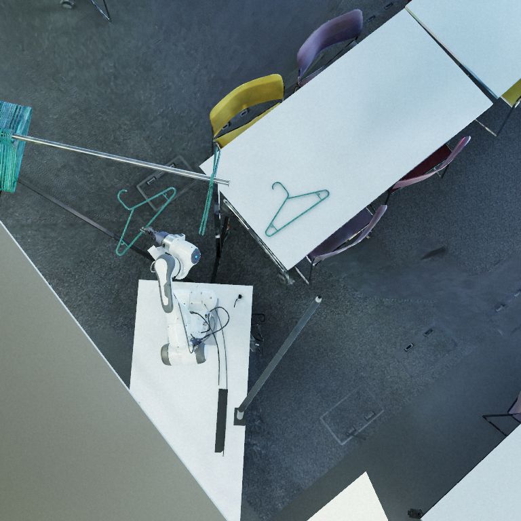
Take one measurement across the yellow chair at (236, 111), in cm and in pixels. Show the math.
Real size ≈ 49.6 cm
Opposite edges: (211, 131), (282, 77)
Size in pixels = √((282 - 211)² + (131 - 77)²) = 89 px
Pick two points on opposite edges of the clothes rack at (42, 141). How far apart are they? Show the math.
Real size ≈ 90.1 cm
Opposite edges: (12, 135), (210, 178)
Size in pixels = √((210 - 12)² + (178 - 135)²) = 203 px
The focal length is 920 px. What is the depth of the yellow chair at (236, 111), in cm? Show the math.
Distance = focal length · real size / size in pixels = 920 · 49.6 / 89 = 512.7 cm
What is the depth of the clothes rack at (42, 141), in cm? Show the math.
Distance = focal length · real size / size in pixels = 920 · 90.1 / 203 = 408.3 cm
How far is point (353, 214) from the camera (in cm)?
497.2
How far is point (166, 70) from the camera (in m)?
5.916
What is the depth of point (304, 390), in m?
5.485
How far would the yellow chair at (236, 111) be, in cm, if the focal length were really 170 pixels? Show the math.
Distance = focal length · real size / size in pixels = 170 · 49.6 / 89 = 94.7 cm
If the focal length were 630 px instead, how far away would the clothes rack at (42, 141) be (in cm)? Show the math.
Distance = focal length · real size / size in pixels = 630 · 90.1 / 203 = 279.6 cm
